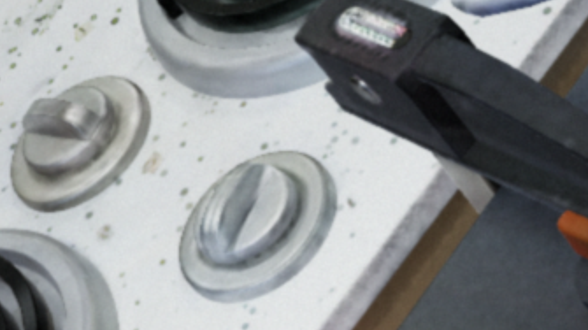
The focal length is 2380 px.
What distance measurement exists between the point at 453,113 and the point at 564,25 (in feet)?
0.88

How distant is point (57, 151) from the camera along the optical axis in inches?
30.69

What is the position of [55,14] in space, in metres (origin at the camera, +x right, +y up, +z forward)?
(-0.085, 0.053, 0.847)

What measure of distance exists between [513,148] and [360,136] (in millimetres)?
277

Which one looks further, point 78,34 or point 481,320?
point 78,34

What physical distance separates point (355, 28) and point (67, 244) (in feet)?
1.06

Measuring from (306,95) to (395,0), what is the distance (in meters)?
0.29

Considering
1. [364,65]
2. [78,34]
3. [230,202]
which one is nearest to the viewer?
[364,65]

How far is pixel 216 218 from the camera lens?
70.5cm

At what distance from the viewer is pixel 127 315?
73.1 centimetres

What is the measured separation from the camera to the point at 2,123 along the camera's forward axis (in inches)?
32.45

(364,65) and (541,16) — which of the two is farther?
(541,16)

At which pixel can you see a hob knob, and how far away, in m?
(222, 229), 0.705 m

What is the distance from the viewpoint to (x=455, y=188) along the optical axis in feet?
2.31

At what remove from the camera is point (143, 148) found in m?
0.78

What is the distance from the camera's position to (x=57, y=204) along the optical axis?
777mm

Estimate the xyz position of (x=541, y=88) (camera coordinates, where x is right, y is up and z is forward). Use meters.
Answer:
(0.045, 0.014, 0.431)

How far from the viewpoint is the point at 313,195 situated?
71.2cm
